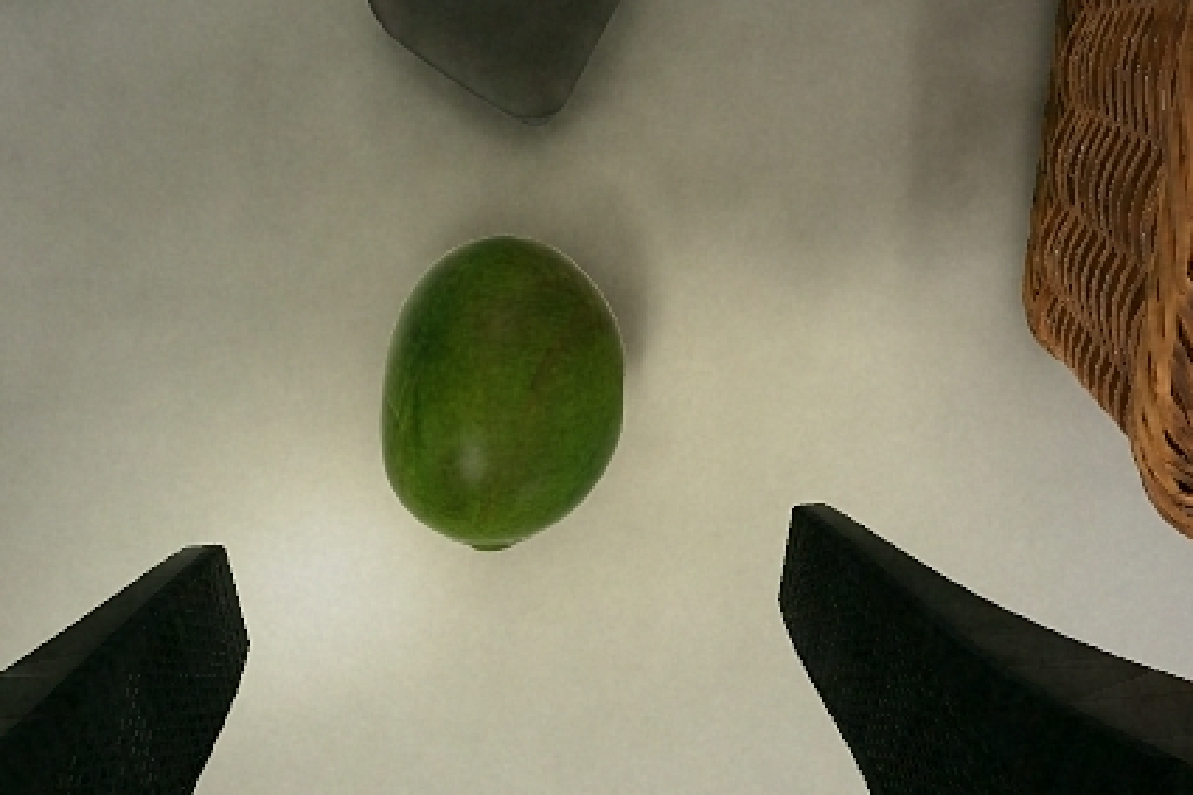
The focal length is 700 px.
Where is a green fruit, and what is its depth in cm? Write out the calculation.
Position in the image: (467, 456)
Edge pixels: (494, 550), (510, 236)
Apparent size = sqrt((510 - 494)^2 + (550 - 236)^2) = 314 px
True size: about 7.9 cm
Distance from the camera = focal length * true size / apparent size = 700 * 7.9 / 314 = 17.6 cm
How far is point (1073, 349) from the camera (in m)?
0.20
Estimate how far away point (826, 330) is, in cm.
23.2
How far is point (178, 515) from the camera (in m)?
0.22
